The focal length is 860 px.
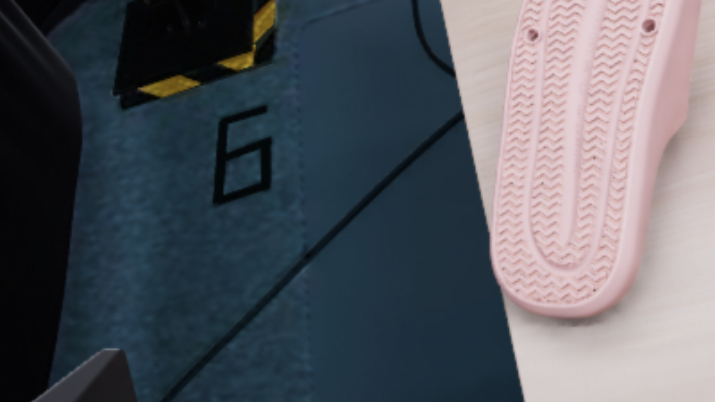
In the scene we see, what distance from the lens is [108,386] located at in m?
0.117

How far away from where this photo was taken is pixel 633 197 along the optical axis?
1.455 ft

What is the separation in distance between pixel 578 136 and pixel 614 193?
4.4cm

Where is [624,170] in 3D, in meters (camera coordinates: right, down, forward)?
(0.143, -0.016, 0.450)

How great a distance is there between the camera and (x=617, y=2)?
0.477 m

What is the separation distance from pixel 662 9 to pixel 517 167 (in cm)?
11.8

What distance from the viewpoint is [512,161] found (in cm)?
49.3

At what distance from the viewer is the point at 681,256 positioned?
47.6 centimetres

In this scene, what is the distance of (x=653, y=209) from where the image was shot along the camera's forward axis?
50.0 cm

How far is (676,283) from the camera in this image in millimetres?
468

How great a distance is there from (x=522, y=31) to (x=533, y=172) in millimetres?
91

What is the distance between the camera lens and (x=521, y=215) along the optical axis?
483 mm

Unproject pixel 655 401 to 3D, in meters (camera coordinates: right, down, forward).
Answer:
(0.154, 0.104, 0.436)

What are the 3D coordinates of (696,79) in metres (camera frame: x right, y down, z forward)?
(0.220, -0.079, 0.542)

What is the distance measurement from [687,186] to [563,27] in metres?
0.120

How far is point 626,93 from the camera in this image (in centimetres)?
46.0
